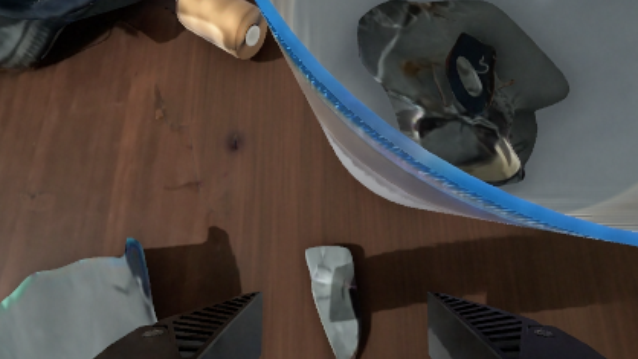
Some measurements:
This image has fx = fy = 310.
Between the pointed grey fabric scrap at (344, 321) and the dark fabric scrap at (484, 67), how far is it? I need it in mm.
approx. 156 mm

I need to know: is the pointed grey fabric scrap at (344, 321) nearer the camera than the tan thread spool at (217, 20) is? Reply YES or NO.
YES

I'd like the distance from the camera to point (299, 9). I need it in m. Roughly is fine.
approx. 0.13 m

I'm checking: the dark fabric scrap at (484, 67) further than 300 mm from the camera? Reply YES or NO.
NO

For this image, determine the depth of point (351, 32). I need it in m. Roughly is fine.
approx. 0.20 m

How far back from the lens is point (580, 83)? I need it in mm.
approx. 155 mm

